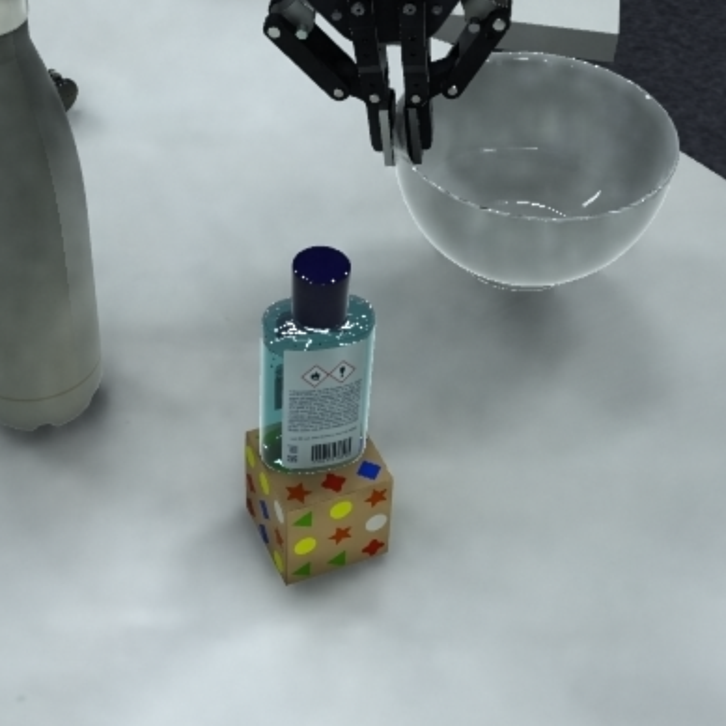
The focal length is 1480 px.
> Need to know the nearer one: the spot at pixel (594, 30) or the patterned cube at pixel (308, 521). Answer in a sentence.
Of the patterned cube at pixel (308, 521) and the spot at pixel (594, 30), the one nearer the lens is the patterned cube at pixel (308, 521).
> Find the distance between the bowl at pixel (488, 178) and the camera. Answer in a sentence.
Measured from the camera, the bowl at pixel (488, 178) is 867 millimetres away.
> I'd like the distance from the camera to the grey metal bottle at pixel (25, 357). Answer in a sentence.
The grey metal bottle at pixel (25, 357) lies at roughly 713 millimetres from the camera.
> Find the depth of the transparent teal bottle at pixel (310, 433). Answer in a sentence.
The transparent teal bottle at pixel (310, 433) lies at roughly 657 millimetres from the camera.
> Of the two, the spot at pixel (665, 594) and the spot at pixel (684, 99), which one is farther back? Answer in a sentence.
Given the spot at pixel (665, 594) and the spot at pixel (684, 99), the farther one from the lens is the spot at pixel (684, 99).
> What's the range from the camera to the spot at pixel (601, 502)? Answer in a sentence.
The spot at pixel (601, 502) appears at a camera distance of 747 millimetres.
> The spot at pixel (443, 467) is how far from the bowl at pixel (488, 178)? Answer in a sentence.
Going straight from the bowl at pixel (488, 178) to the spot at pixel (443, 467) covers 198 millimetres.
